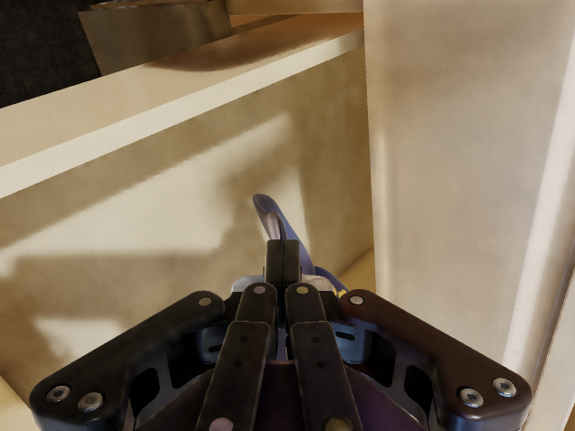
Q: I need to know: is the surface at <316, 11> nearer the camera than the surface at <253, 386> is? Yes or no?
A: no
Q: I need to know: is the surface at <306, 75> nearer the camera than the surface at <296, 411> is? Yes or no?
A: no
Q: I need to know: is the surface at <388, 191> nearer the camera than the surface at <40, 158> is? Yes or no?
A: no
Q: What depth does the camera see the surface at <18, 295> at, in millimetres? Number only.
A: 267
Q: Can you estimate how far the surface at <40, 158> is from the surface at <296, 411>, in millimetres? Number only.
A: 138
